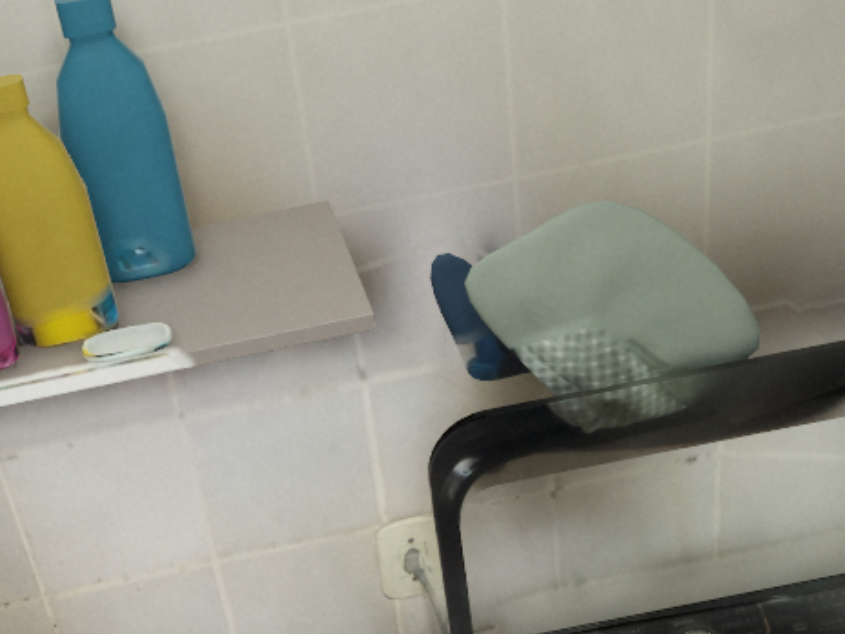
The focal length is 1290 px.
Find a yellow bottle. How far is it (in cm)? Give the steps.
Position in the image: (48, 250)
Opposite edges: (0, 76), (71, 344)
Size in pixels = √((71 - 0)² + (344 - 76)²) = 277 px
True size ≈ 24.1 cm
Depth = focal length × true size / size in pixels = 1290 × 24.1 / 277 = 112.2 cm
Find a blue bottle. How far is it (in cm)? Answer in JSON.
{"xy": [113, 82], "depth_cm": 114.6}
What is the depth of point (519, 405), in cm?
117.6
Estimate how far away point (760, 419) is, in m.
1.20
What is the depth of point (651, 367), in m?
1.18
